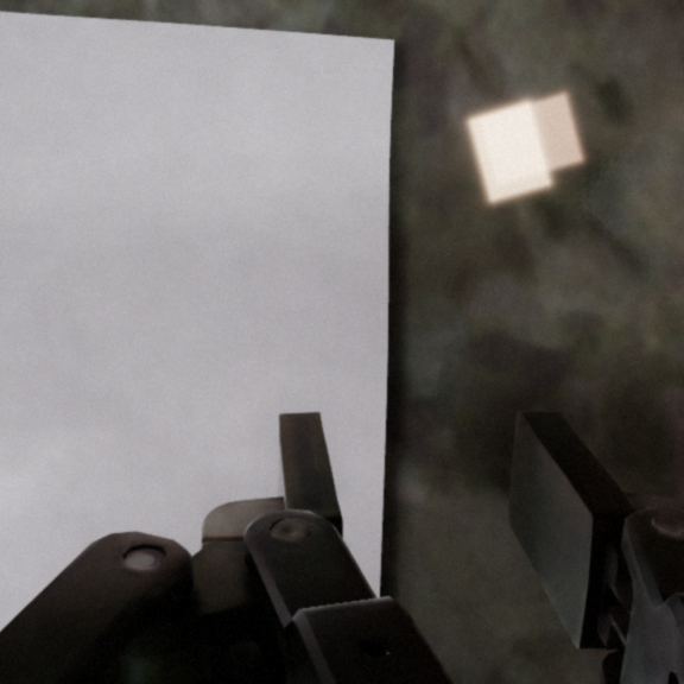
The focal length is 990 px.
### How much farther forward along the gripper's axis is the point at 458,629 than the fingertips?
about 1.6 centimetres

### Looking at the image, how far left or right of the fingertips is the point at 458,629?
right: 1.5 centimetres

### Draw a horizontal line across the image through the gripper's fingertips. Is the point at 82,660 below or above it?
below

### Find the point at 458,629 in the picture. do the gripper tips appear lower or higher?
higher

